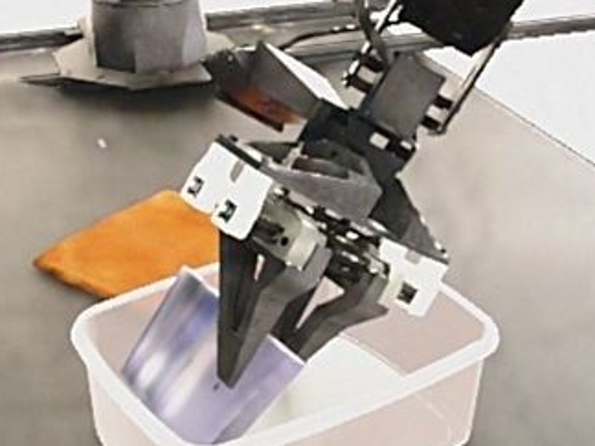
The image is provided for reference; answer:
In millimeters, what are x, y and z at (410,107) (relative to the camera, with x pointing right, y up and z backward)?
(55, 57, -503)

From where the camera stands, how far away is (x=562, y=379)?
2.118ft

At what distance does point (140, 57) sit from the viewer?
3.463 ft

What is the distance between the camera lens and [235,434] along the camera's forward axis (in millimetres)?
516

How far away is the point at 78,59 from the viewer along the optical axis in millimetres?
1104

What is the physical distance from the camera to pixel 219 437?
0.512m

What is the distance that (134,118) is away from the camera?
101.9cm

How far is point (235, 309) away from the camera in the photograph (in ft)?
1.685

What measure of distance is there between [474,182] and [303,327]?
0.407 meters

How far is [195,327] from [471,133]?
1.699 feet

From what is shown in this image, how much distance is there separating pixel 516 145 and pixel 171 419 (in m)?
0.544

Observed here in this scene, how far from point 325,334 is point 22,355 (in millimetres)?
229

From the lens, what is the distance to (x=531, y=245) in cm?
79.9

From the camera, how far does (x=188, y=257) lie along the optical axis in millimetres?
750

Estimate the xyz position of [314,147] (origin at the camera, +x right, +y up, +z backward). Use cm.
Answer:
(0.9, 3.9, -52.0)

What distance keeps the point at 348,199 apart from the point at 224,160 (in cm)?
6.1

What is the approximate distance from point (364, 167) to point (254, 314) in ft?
0.293

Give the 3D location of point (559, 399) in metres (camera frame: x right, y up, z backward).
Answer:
(0.156, -0.106, -0.627)
